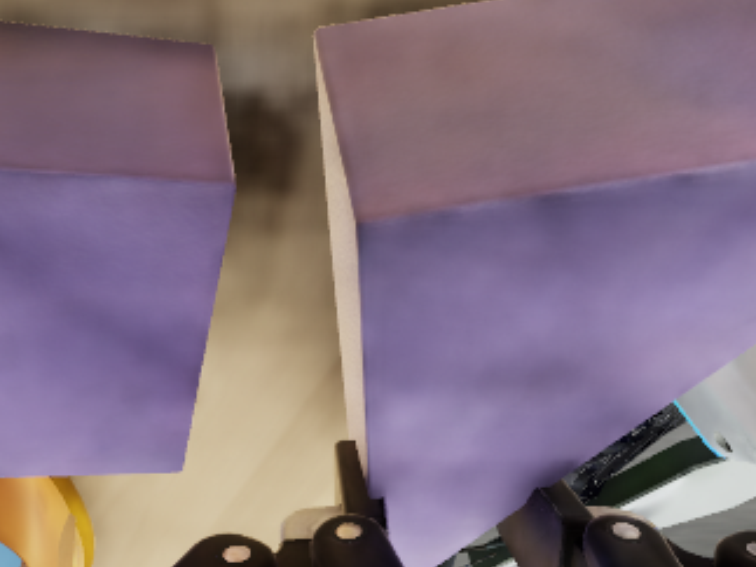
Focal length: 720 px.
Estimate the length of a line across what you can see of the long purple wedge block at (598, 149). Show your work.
Actual span ≈ 6.0 cm
Edges: (495, 0), (739, 353)
Span in the image = √((739 − 495)² + (353 − 0)²) = 429 px
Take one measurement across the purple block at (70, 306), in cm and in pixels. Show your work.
Actual span ≈ 8.2 cm
Edges: (52, 475), (101, 32)
Span in the image = √((101 − 52)² + (475 − 32)²) = 446 px
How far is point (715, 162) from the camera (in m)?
0.074
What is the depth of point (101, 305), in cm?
10.8
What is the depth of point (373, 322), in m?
0.089
